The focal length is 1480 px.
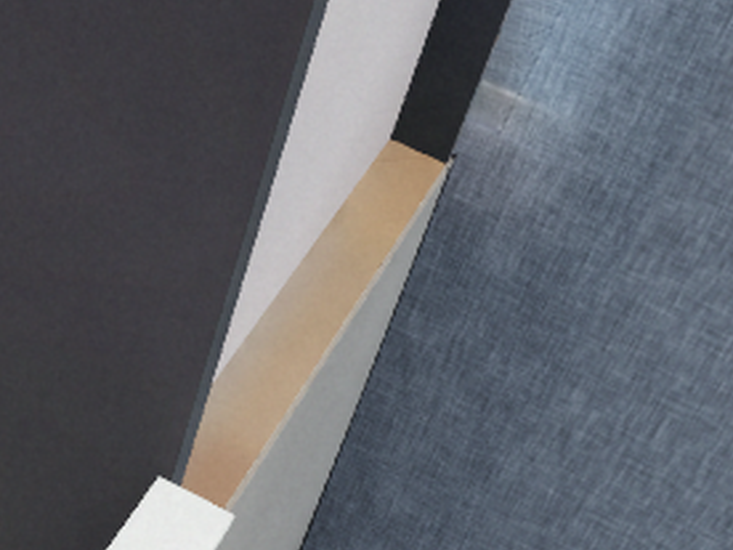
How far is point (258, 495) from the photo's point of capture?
1.927ft

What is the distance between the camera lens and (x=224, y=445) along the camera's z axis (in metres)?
0.532

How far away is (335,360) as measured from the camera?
2.076 feet

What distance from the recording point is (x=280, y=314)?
0.594 m

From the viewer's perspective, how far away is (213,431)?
536mm

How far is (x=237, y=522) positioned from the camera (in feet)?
1.838

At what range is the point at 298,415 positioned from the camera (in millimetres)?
594

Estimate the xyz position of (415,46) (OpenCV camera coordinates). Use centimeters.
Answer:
(2.1, -10.1, 65.8)

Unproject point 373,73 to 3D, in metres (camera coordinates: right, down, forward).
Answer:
(0.002, -0.079, 0.584)

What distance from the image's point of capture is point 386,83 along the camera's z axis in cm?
62.7

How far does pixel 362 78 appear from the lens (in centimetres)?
56.7

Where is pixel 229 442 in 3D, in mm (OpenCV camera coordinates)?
(-49, 60, 534)
